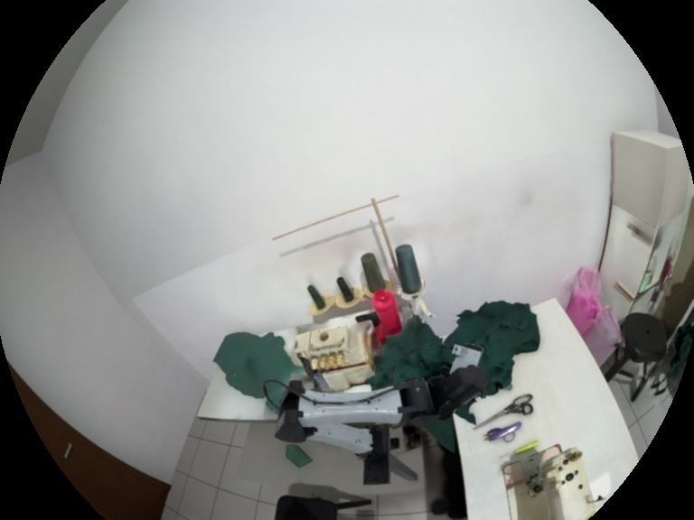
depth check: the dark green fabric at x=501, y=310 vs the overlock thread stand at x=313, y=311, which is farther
The overlock thread stand.

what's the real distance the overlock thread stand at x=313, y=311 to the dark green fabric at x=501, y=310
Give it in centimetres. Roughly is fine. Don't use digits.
Seventy-nine centimetres.

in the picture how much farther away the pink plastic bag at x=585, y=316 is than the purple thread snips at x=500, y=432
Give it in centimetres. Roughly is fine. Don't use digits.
Forty-seven centimetres.

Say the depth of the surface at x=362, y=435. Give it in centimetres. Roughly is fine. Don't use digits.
Forty-nine centimetres.

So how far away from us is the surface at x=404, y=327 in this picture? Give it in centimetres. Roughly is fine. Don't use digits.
Ninety-eight centimetres.

